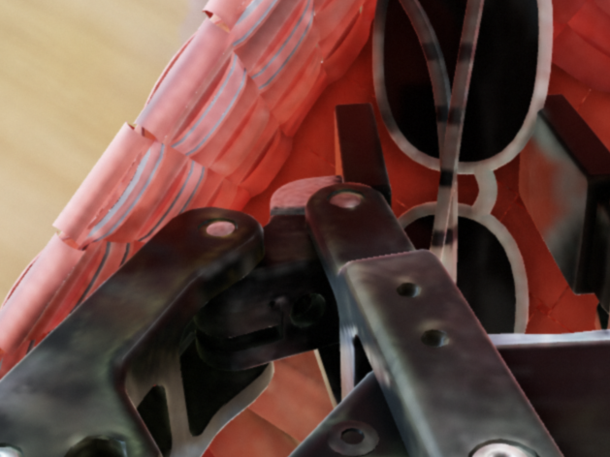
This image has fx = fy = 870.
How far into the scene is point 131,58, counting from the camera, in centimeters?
19.9 cm.
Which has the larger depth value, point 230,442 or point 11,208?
Point 11,208.
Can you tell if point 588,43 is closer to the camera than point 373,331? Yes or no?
No.
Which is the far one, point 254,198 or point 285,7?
Point 254,198.
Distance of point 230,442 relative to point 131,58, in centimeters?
9.0 cm.
